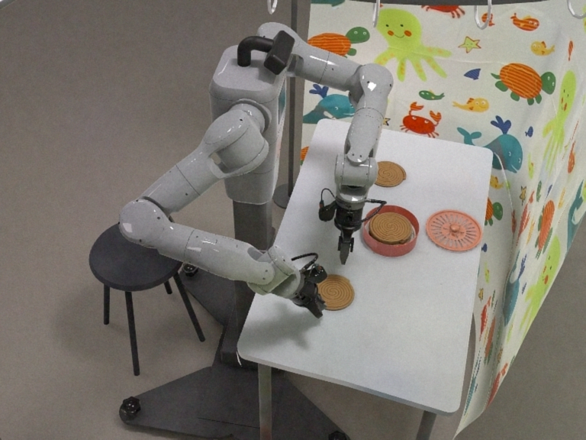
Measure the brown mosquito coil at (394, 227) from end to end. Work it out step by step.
True span ~ 12.3 cm
Edge pixels: (368, 227), (411, 227)
Apparent span = 411 - 368 = 43 px
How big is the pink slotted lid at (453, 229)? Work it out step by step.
True span ~ 16.3 cm
Edge pixels: (426, 221), (481, 239)
Apparent span = sqrt((481 - 426)**2 + (239 - 221)**2) = 58 px
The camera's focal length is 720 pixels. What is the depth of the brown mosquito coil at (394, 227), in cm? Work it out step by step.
Depth = focal length * true span / apparent span = 720 * 12.3 / 43 = 206.0 cm
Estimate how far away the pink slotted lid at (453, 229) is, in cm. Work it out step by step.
Depth = focal length * true span / apparent span = 720 * 16.3 / 58 = 202.3 cm
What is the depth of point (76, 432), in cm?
241.9
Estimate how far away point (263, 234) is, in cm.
212.7
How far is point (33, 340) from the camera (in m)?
2.672
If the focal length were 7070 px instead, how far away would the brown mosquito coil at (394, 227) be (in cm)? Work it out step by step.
Depth = focal length * true span / apparent span = 7070 * 12.3 / 43 = 2022.3 cm
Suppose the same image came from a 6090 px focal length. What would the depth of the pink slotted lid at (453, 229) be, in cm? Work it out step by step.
Depth = focal length * true span / apparent span = 6090 * 16.3 / 58 = 1711.5 cm
